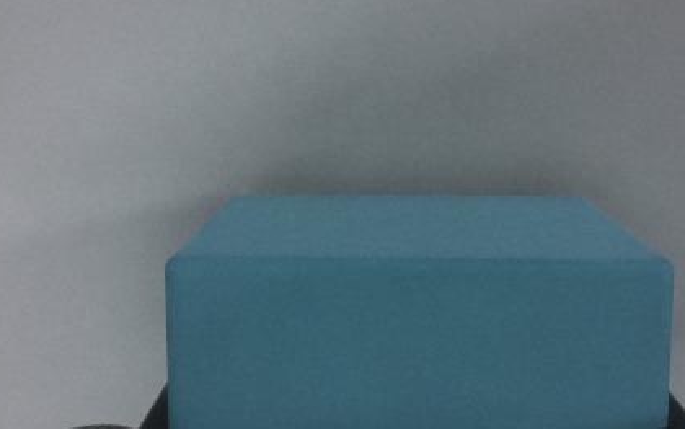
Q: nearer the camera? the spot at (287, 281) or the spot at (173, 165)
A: The spot at (287, 281) is in front.
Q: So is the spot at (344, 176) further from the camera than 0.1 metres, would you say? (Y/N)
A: Y
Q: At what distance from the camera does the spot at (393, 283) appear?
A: 0.133 metres.
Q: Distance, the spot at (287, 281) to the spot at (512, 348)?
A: ~0.028 metres
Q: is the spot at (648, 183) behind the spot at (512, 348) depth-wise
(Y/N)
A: Y
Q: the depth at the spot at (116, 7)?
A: 0.196 metres from the camera.
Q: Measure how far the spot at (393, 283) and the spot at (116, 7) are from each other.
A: Close to 0.088 metres.
